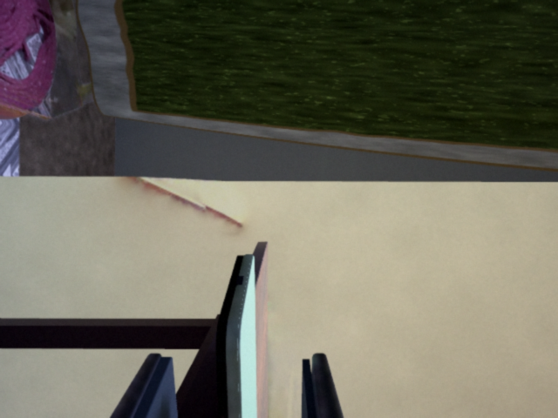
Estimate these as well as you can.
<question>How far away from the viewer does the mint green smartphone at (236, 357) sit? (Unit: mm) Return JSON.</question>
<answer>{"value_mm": 129}</answer>
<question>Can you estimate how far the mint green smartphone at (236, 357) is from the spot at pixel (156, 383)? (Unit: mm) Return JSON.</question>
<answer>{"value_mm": 36}</answer>
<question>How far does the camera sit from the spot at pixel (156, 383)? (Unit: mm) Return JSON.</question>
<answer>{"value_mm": 97}</answer>
